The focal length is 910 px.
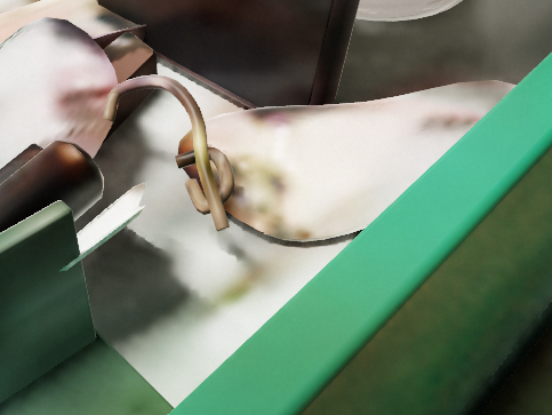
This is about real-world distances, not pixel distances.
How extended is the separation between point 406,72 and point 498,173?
0.115 meters

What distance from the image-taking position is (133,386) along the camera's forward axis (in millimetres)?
163

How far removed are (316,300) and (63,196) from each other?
7.7 centimetres

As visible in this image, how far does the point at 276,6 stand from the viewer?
20.4 centimetres

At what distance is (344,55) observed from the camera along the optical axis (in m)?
0.206

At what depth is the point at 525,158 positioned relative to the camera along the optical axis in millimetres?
129

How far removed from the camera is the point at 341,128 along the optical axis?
7.91 inches

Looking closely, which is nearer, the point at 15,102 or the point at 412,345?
the point at 412,345

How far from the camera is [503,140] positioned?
0.131 metres

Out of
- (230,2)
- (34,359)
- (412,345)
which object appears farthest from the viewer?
(230,2)

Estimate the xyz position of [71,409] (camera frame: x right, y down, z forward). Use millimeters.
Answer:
(-36, 36, 160)

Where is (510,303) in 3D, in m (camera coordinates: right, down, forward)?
(0.039, 0.016, 0.154)

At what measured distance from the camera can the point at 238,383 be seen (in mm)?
101

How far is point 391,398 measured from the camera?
0.407 feet

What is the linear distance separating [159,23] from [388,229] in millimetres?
128

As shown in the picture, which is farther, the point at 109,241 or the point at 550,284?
the point at 109,241

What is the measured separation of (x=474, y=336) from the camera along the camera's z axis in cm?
14.5

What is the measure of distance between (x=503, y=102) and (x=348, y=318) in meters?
0.048

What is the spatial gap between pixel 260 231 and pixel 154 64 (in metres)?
0.056

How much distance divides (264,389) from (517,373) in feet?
0.258

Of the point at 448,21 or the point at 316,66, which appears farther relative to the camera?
the point at 448,21

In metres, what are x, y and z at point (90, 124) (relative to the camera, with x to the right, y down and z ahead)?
(-0.039, -0.017, 0.190)

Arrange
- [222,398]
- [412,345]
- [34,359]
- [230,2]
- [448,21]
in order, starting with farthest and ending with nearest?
[448,21] > [230,2] > [34,359] > [412,345] > [222,398]
